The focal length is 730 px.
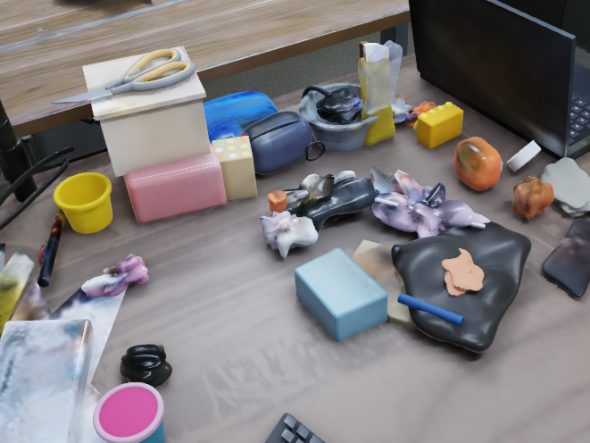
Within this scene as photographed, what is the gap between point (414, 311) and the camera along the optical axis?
85.5cm

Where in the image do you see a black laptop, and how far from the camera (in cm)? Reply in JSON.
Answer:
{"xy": [552, 113], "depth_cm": 104.0}

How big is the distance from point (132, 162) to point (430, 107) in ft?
1.604

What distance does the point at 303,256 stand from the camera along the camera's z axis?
0.979 meters

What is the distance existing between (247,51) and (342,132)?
248 millimetres

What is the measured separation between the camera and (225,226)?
103.4cm

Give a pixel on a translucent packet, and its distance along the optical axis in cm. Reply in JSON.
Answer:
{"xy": [384, 75], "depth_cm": 100.6}

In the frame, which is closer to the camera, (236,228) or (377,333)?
(377,333)

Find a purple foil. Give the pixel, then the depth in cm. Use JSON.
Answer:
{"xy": [419, 195], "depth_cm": 99.6}

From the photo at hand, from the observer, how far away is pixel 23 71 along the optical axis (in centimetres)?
122.6

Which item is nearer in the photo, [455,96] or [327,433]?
[327,433]

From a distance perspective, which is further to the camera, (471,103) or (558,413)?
(471,103)

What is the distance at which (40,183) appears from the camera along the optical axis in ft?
3.724

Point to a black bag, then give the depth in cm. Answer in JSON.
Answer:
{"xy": [454, 298], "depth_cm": 85.9}

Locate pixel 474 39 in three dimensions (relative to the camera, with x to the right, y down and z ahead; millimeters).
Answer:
(269, -272, 1095)

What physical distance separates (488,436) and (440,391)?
0.232ft

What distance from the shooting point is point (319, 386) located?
0.822 metres

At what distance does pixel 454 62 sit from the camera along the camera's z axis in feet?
3.849

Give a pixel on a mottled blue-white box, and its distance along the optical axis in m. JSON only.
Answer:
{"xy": [23, 395], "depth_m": 0.799}

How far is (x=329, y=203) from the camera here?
98.5cm

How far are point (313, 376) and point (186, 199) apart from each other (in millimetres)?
339

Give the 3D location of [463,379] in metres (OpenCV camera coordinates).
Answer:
(0.189, 0.177, 0.818)
